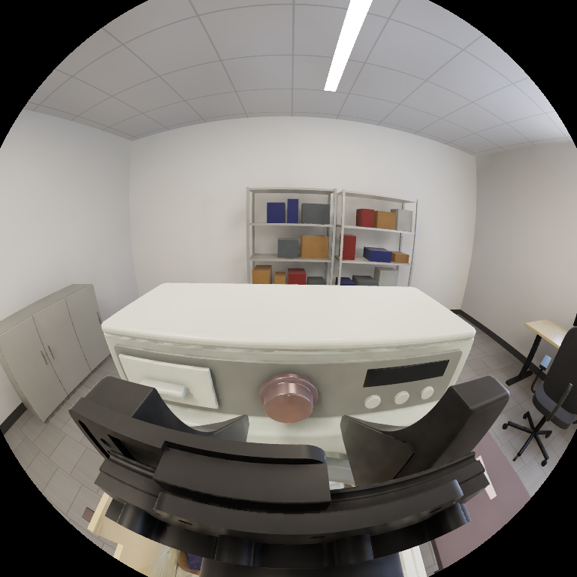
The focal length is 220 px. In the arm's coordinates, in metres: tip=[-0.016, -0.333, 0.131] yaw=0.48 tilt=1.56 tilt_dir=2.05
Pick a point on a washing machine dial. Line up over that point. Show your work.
Washing machine dial: pixel (288, 403)
Where the gripper would land: (291, 476)
Offset right in the picture ≈ -0.004 m
Offset up in the picture ≈ 0.018 m
Picture right, in the arm's axes = (cos(yaw), sin(yaw)) = (cos(0.48), sin(0.48)) = (0.887, 0.462)
Picture up, in the arm's axes = (-sin(yaw), cos(yaw)) = (-0.462, 0.887)
Move = offset right × picture right + offset up × picture up = -0.004 × (0.887, 0.462) + 0.018 × (-0.462, 0.887) = (-0.012, 0.014) m
New position = tip + move = (-0.016, -0.333) + (-0.012, 0.014) = (-0.028, -0.319) m
Length of the move = √((-0.012)² + 0.014²) = 0.018 m
Lined up already (within 0.02 m)? 0.018 < 0.02, so yes
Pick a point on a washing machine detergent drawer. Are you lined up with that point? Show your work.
Washing machine detergent drawer: pixel (159, 376)
Where the gripper would land: (291, 476)
Offset right in the picture ≈ -0.123 m
Offset up in the picture ≈ 0.032 m
Picture right, in the arm's axes = (cos(yaw), sin(yaw)) = (cos(0.48), sin(0.48)) = (0.887, 0.462)
Picture up, in the arm's axes = (-sin(yaw), cos(yaw)) = (-0.462, 0.887)
Move = offset right × picture right + offset up × picture up = -0.123 × (0.887, 0.462) + 0.032 × (-0.462, 0.887) = (-0.124, -0.028) m
New position = tip + move = (-0.016, -0.333) + (-0.124, -0.028) = (-0.140, -0.361) m
Length of the move = √((-0.124)² + (-0.028)²) = 0.127 m
Lined up (within 0.02 m)? 0.127 ≥ 0.02, so no
